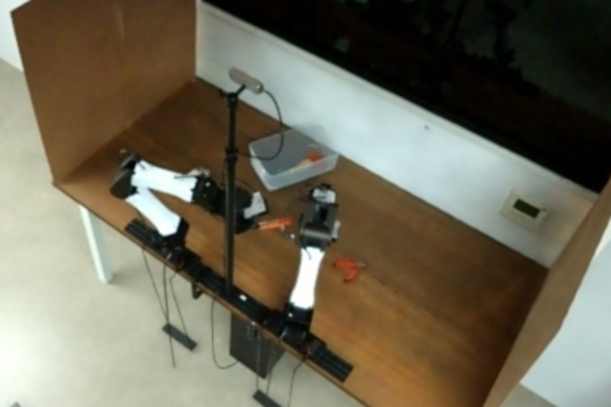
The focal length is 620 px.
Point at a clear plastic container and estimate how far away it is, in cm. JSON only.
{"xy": [319, 138], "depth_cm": 247.1}
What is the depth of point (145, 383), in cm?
258.7
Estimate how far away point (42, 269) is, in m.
2.917
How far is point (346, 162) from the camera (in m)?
2.445
